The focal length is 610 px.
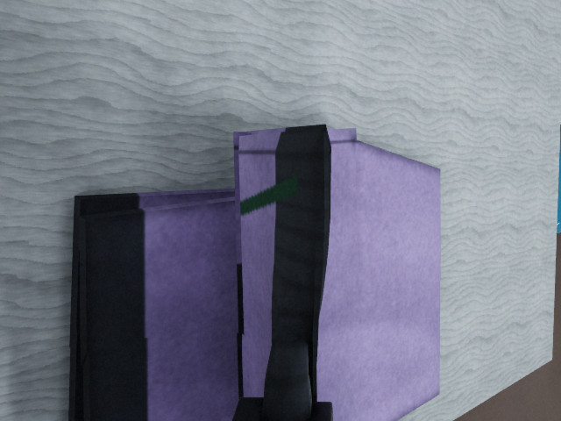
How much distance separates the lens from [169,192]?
235 millimetres

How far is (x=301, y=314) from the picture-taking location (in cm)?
16.0

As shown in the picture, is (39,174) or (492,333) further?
(492,333)

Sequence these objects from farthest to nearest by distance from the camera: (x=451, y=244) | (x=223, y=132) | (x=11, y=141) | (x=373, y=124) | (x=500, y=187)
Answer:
(x=500, y=187) > (x=451, y=244) > (x=373, y=124) > (x=223, y=132) > (x=11, y=141)

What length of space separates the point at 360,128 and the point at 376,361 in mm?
123

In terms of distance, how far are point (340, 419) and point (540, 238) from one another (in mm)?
306

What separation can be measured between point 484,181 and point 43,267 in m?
0.33

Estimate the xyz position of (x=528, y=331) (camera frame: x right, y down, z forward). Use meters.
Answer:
(0.207, 0.101, 0.510)

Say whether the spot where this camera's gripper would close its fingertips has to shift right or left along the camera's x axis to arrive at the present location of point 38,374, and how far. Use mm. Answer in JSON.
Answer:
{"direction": "left", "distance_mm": 83}

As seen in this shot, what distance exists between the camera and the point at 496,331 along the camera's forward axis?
18.31 inches

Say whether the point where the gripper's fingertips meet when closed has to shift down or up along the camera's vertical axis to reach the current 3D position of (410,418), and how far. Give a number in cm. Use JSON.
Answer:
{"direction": "down", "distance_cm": 6.9}

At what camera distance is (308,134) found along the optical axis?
0.530ft

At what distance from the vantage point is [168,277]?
23.0cm

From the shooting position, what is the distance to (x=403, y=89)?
0.35 metres

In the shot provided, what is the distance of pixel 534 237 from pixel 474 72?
6.62 inches

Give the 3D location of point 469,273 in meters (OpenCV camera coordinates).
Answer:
(0.132, 0.044, 0.427)

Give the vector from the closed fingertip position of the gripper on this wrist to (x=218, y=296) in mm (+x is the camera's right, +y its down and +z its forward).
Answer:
(-27, -25, 88)

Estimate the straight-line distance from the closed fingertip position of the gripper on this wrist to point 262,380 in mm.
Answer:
45

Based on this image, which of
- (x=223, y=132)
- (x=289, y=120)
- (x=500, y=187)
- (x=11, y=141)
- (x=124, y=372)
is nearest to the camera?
(x=11, y=141)

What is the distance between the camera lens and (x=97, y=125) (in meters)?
0.21

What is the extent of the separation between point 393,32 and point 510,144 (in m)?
0.17

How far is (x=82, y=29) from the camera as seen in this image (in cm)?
20.9

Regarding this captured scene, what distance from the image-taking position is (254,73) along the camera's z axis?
0.27m

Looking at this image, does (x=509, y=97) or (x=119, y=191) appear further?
(x=509, y=97)

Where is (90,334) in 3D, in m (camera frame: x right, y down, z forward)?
(-0.064, 0.042, 0.207)

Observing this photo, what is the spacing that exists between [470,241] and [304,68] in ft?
0.66
